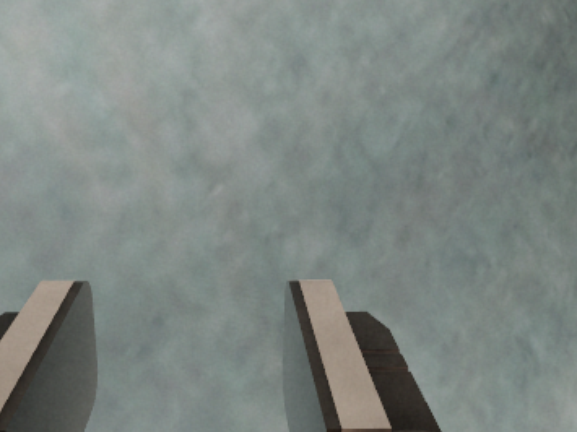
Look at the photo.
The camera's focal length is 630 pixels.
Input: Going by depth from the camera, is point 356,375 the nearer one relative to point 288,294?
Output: yes
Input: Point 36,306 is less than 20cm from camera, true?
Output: yes
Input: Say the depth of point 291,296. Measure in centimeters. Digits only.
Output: 9.2
